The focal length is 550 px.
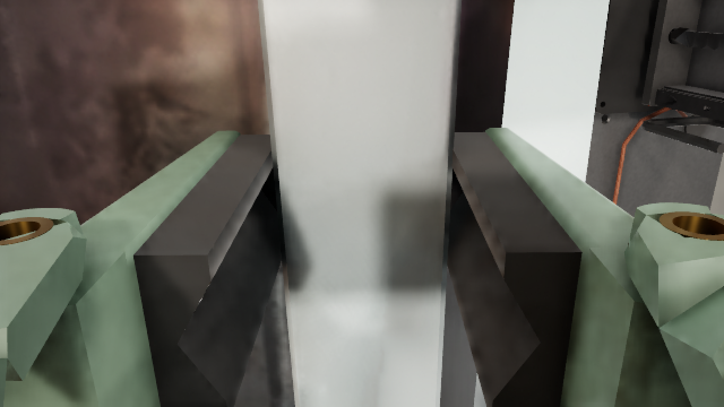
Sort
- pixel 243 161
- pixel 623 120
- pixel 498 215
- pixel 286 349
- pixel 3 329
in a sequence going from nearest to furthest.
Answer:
pixel 3 329, pixel 498 215, pixel 243 161, pixel 286 349, pixel 623 120

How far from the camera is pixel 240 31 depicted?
0.321 feet

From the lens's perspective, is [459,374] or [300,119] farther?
[459,374]

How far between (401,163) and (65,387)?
0.058m

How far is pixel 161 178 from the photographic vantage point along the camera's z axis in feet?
0.248

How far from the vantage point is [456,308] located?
0.384ft

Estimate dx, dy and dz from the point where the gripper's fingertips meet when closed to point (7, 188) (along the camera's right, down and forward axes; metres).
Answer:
(-0.070, 0.000, 0.005)

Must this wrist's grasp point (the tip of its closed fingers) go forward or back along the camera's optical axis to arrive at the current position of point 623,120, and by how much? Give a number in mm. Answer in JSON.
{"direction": "forward", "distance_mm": 538}

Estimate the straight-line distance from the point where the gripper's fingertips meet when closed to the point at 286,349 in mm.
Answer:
42

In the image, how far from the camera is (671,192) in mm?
696

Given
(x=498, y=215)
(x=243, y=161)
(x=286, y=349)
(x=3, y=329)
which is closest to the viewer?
(x=3, y=329)

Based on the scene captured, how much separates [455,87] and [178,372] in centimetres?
5.7

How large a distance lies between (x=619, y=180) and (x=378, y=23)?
64.7 cm

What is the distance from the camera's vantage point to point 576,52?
190 mm

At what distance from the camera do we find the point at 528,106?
192 millimetres

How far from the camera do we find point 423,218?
0.309ft

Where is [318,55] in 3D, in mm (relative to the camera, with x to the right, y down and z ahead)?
(-7, -23, 85)

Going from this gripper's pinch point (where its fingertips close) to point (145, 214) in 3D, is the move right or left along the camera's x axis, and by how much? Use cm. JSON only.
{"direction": "left", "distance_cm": 2.5}

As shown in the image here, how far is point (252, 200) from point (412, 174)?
2.8 centimetres

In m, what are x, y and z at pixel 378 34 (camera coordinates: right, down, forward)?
(0.002, -0.026, 0.084)

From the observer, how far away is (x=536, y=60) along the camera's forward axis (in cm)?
18.7

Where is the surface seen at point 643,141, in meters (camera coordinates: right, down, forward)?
(0.334, -0.073, 0.659)

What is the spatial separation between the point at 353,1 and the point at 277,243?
0.043m

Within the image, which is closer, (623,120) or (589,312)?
(589,312)

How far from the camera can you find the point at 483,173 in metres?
0.078

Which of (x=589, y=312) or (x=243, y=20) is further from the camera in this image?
(x=243, y=20)
